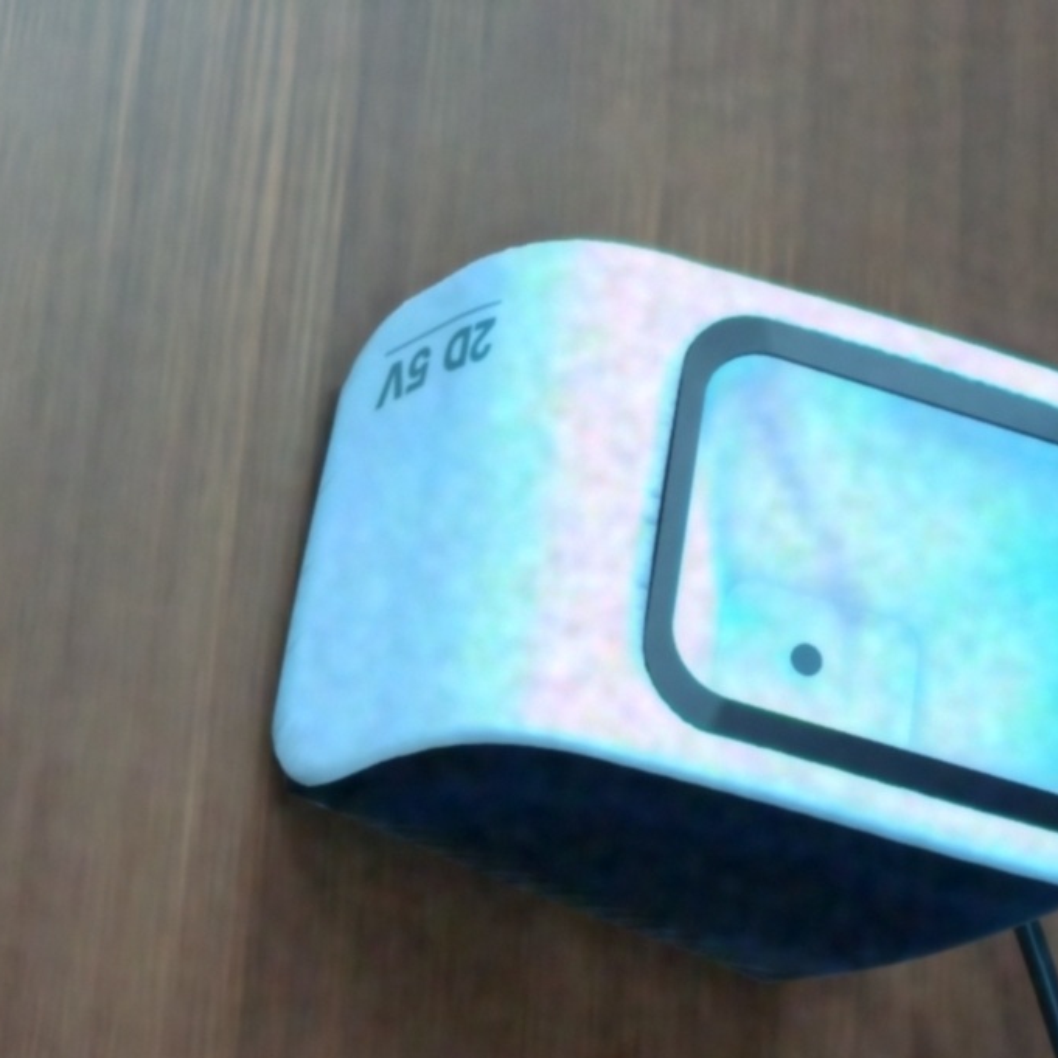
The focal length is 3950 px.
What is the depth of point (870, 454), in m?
0.619
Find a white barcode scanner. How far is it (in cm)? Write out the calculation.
Pixel: (701, 654)
Opposite edges: (667, 942), (848, 306)
Apparent size = √((848 - 667)² + (942 - 306)²) = 661 px
Actual size ≈ 10.4 cm
Distance from the camera = focal length × actual size / apparent size = 3950 × 10.4 / 661 = 62.1 cm
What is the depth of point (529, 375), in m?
0.598
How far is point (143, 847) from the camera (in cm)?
59.0
